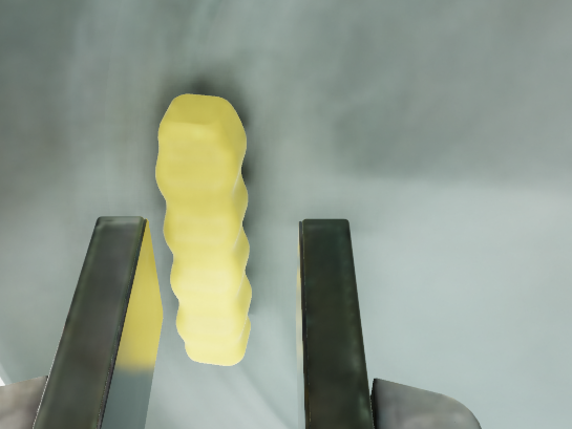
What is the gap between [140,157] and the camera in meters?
0.107

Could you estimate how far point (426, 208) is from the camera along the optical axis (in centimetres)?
10.6

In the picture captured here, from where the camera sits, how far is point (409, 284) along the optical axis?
117 millimetres

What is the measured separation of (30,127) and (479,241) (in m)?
0.069

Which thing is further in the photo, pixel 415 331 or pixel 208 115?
pixel 415 331

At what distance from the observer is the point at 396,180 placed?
0.340ft

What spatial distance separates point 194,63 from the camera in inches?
3.83

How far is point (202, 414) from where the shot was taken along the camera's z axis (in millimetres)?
145

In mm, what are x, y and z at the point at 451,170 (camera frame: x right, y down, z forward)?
(24, -6, 100)

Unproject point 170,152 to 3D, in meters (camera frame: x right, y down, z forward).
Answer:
(-0.016, -0.008, 0.093)

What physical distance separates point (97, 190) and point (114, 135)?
0.42 inches

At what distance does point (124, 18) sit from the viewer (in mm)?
89

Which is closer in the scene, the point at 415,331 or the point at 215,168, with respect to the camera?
the point at 215,168

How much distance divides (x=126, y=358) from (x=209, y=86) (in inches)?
1.63

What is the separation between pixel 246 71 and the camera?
3.85 inches

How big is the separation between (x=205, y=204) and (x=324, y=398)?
0.037 m

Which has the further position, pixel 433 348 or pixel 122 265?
pixel 433 348

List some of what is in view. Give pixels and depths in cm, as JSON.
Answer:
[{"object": "yellow potato chip", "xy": [203, 286], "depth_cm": 10.9}]
